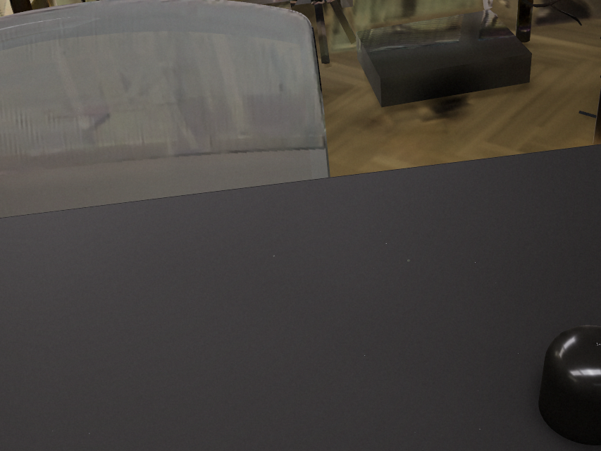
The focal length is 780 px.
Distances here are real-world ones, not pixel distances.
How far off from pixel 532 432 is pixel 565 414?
0.082 feet

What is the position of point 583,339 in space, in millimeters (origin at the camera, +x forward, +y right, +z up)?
(432, 155, -63)

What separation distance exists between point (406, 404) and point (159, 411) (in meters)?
0.154

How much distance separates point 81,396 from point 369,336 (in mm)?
193

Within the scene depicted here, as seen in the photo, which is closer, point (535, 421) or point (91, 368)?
point (535, 421)

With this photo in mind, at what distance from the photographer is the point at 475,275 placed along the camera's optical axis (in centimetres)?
56.3

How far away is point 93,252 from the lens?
62.8 centimetres

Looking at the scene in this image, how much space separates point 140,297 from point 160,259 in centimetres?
4.4

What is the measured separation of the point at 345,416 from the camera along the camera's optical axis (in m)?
0.471

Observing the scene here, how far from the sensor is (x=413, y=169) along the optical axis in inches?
26.89

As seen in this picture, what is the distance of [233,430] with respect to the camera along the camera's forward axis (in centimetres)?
47.0

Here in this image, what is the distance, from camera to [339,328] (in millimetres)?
532

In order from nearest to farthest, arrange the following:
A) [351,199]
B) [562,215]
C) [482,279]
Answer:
[482,279] < [562,215] < [351,199]

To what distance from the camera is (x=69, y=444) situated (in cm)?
47.2

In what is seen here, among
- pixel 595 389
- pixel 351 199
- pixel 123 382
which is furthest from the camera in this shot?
pixel 351 199

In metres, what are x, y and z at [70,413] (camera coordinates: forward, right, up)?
(0.492, -0.146, -0.119)

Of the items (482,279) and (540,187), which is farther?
(540,187)

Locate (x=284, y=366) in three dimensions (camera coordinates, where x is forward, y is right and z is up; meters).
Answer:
(0.509, -0.011, -0.092)

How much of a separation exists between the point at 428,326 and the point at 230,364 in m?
0.135

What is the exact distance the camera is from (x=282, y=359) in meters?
0.513

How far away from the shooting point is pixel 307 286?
1.871 feet

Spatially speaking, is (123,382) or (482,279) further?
(482,279)

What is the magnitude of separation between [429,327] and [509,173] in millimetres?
201
